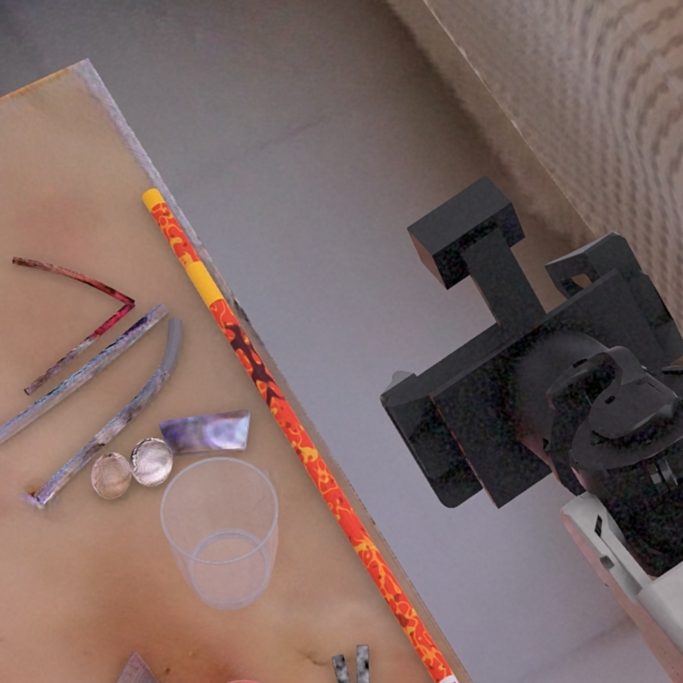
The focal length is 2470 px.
dist the clear cup at x=227, y=539 to the point at x=648, y=180? -> Around 1.7 ft.
I'd like the distance from the camera to the clear cup at x=227, y=539. -> Roughly 5.5 ft.
What's farther from the viewpoint: the thin bent rod at x=120, y=313 or the point at x=451, y=4? -> The point at x=451, y=4 is farther.
Checking: how far is the small whitish ball at x=153, y=449 from my camera right now? -> I'd say 5.5 ft.
Which one is more in the foreground, the point at x=611, y=181 or the grey cord at x=162, y=374? -> The grey cord at x=162, y=374 is the nearer one.
Can you see whether the point at x=478, y=391 or the point at x=648, y=180 is farther from the camera? -> The point at x=648, y=180 is the more distant one.
What distance is the point at x=622, y=191 from the camera at? -> Roughly 6.7 ft from the viewpoint.
